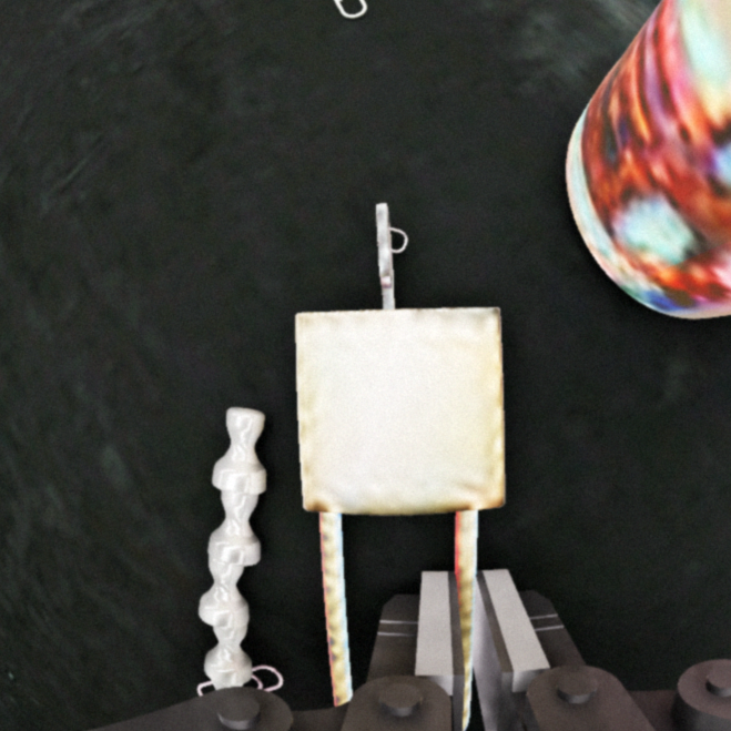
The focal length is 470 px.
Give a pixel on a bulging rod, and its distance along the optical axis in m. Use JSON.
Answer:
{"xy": [222, 611], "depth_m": 0.086}

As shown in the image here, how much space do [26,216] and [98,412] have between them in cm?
6.1

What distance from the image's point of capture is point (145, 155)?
101 mm

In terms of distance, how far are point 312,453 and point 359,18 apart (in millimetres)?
101

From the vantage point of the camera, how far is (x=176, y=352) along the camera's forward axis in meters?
0.099

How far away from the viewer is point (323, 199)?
95mm

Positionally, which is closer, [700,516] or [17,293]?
[700,516]

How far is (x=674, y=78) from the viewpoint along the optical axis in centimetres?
3.9

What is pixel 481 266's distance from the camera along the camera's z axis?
91mm

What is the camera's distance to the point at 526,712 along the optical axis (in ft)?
0.147

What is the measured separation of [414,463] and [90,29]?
6.21 inches

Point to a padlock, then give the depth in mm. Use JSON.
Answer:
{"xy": [438, 383], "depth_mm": 79}

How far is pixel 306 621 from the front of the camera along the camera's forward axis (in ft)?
0.317

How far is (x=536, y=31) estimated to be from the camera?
8.8cm

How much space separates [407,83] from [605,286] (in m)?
0.064

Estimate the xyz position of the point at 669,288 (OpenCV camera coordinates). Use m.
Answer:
(0.052, -0.012, 0.068)

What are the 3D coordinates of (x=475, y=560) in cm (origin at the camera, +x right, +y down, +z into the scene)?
(2.0, 3.8, 8.4)
